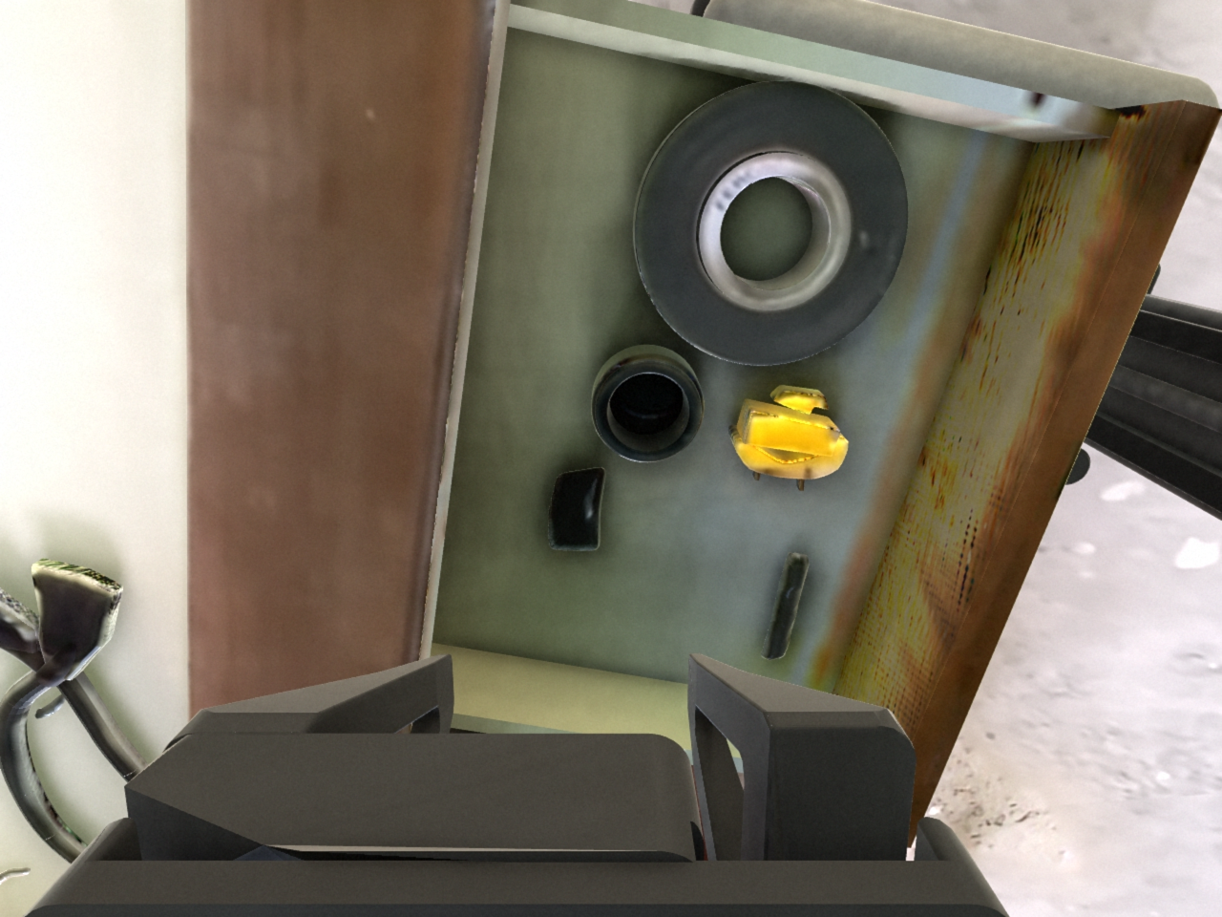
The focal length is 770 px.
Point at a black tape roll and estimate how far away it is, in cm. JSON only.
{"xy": [810, 313], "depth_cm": 22.3}
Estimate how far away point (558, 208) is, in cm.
23.1
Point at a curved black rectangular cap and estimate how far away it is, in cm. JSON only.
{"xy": [572, 511], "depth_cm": 25.8}
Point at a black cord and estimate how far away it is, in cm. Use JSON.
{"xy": [71, 614], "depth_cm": 21.0}
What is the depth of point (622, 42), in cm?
20.1
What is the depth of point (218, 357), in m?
0.19
